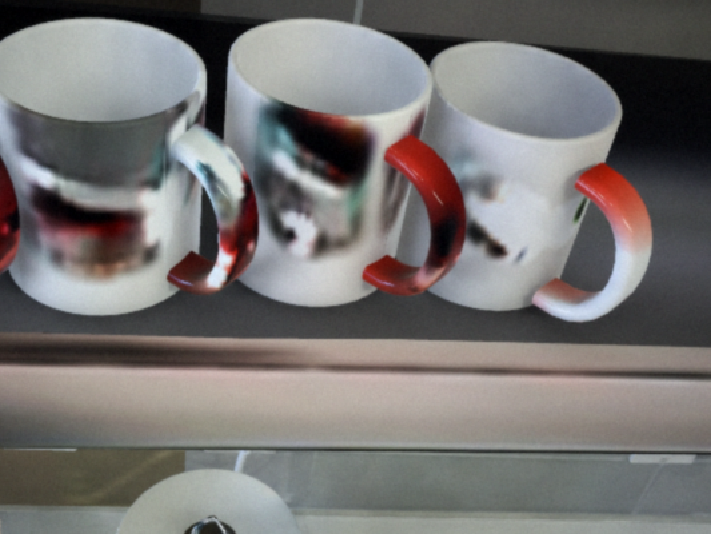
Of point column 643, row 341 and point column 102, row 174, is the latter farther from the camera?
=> no
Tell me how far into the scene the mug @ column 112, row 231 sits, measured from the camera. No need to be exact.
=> 0.34 m
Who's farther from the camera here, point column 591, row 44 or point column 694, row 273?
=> point column 591, row 44
